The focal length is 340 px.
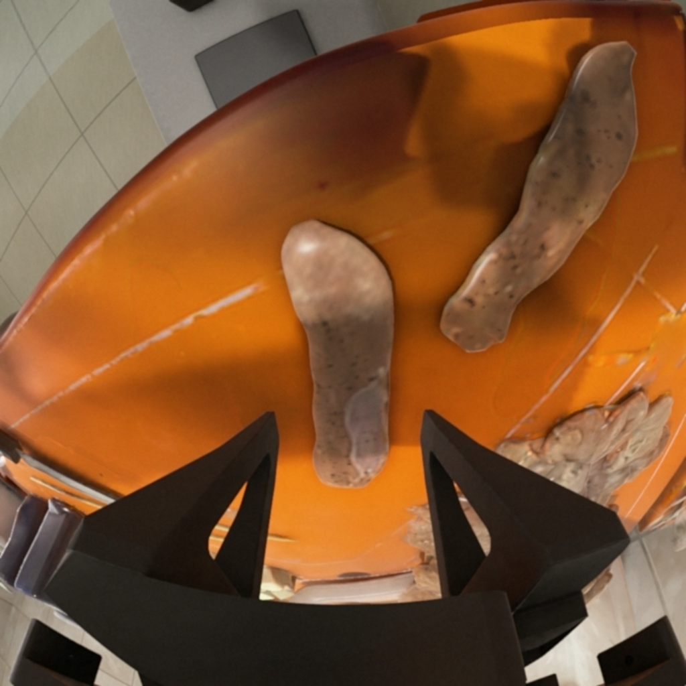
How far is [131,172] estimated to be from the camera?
69.1 centimetres

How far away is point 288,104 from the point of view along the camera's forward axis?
0.231ft

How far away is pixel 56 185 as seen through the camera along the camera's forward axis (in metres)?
0.677

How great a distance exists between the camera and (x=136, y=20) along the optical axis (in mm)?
337

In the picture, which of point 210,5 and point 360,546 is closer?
point 360,546

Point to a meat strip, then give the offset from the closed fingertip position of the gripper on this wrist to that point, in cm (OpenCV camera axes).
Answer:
(354, 437), offset (0.2, 1.0, 2.0)

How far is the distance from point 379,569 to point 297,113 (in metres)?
0.344

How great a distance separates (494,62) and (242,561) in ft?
0.506

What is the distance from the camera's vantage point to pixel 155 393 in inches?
5.19

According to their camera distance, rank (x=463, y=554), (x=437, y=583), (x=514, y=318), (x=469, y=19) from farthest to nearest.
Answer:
(x=437, y=583) > (x=514, y=318) > (x=463, y=554) > (x=469, y=19)

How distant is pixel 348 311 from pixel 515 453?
0.118 meters

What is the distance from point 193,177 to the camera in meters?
0.081

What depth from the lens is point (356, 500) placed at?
0.595 ft

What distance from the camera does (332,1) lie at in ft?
1.173

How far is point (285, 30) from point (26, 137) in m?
0.899

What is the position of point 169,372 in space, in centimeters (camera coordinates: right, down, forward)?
(-7.0, 1.2, 12.4)

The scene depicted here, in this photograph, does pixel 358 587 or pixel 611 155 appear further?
pixel 358 587

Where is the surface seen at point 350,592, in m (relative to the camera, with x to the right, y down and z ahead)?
(0.007, 0.252, 0.277)
